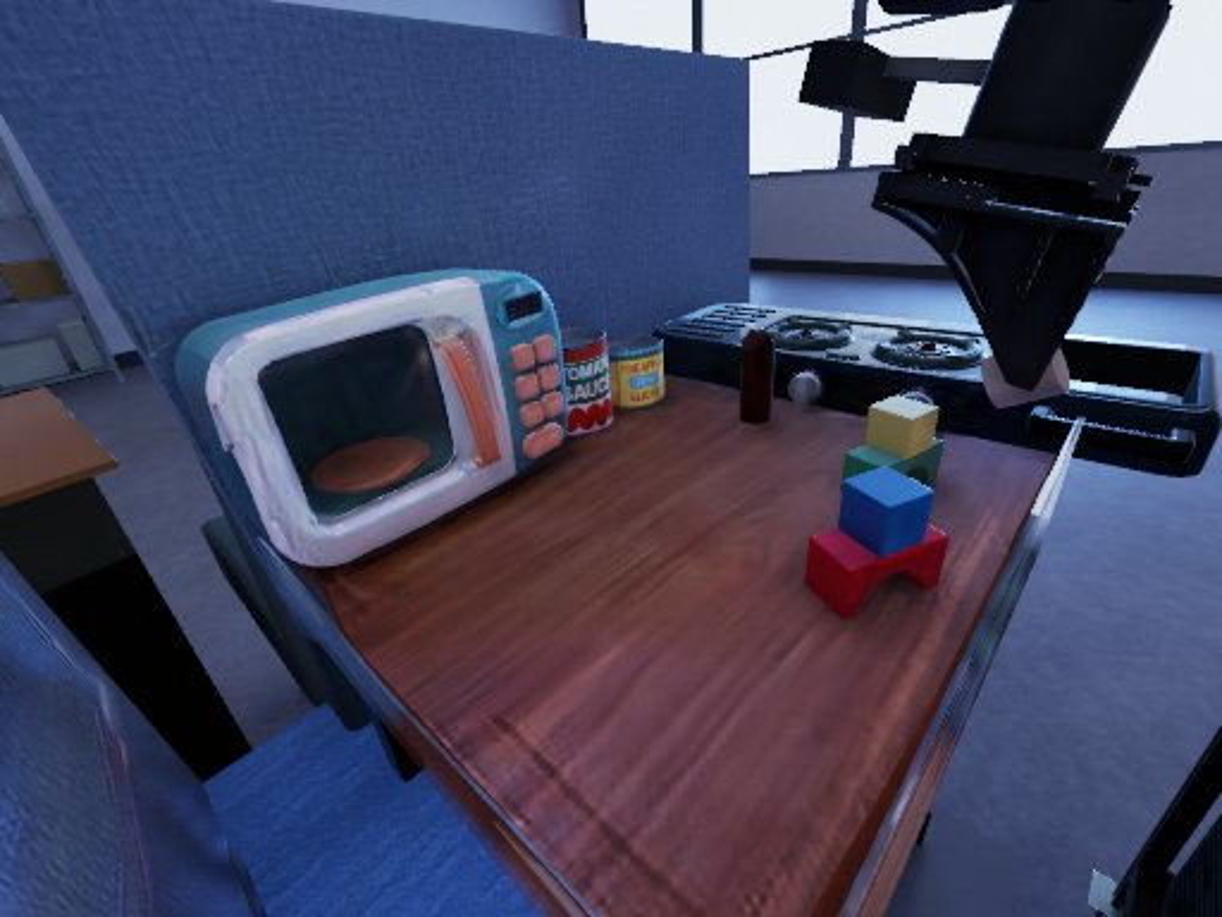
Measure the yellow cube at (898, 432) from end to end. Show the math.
Actual span: about 3.8 cm
Opposite edges: (892, 455), (908, 399)
Span in pixels = sqrt((908 - 892)^2 + (455 - 399)^2) = 58 px
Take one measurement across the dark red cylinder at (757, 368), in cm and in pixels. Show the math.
Actual span: about 7.9 cm
Opposite edges: (754, 424), (759, 332)
Span in pixels = sqrt((759 - 754)^2 + (424 - 332)^2) = 92 px
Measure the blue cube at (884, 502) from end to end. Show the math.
Actual span: about 4.3 cm
Opposite edges: (873, 553), (892, 470)
Span in pixels = sqrt((892 - 873)^2 + (553 - 470)^2) = 85 px
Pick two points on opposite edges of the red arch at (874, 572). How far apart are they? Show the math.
Actual span: about 6.7 cm
Opposite edges: (804, 575), (940, 571)
Span in pixels = sqrt((940 - 804)^2 + (575 - 571)^2) = 136 px
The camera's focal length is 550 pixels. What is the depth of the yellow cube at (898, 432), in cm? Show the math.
Distance from the camera = focal length * actual span / span in pixels = 550 * 3.8 / 58 = 36.0 cm
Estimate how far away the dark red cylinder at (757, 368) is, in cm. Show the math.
Distance from the camera = focal length * actual span / span in pixels = 550 * 7.9 / 92 = 47.2 cm
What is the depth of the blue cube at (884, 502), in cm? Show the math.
Distance from the camera = focal length * actual span / span in pixels = 550 * 4.3 / 85 = 27.8 cm
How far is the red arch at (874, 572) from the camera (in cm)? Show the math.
Distance from the camera = focal length * actual span / span in pixels = 550 * 6.7 / 136 = 27.1 cm
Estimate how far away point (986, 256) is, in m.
0.265
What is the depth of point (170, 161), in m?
0.312
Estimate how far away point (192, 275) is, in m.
0.333
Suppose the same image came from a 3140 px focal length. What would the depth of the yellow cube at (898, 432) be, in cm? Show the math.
Distance from the camera = focal length * actual span / span in pixels = 3140 * 3.8 / 58 = 205.7 cm
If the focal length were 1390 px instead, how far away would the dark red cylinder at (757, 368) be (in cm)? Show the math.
Distance from the camera = focal length * actual span / span in pixels = 1390 * 7.9 / 92 = 119.4 cm
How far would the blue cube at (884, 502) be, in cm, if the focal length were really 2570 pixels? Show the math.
Distance from the camera = focal length * actual span / span in pixels = 2570 * 4.3 / 85 = 130.0 cm
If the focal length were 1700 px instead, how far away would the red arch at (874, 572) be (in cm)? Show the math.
Distance from the camera = focal length * actual span / span in pixels = 1700 * 6.7 / 136 = 83.8 cm
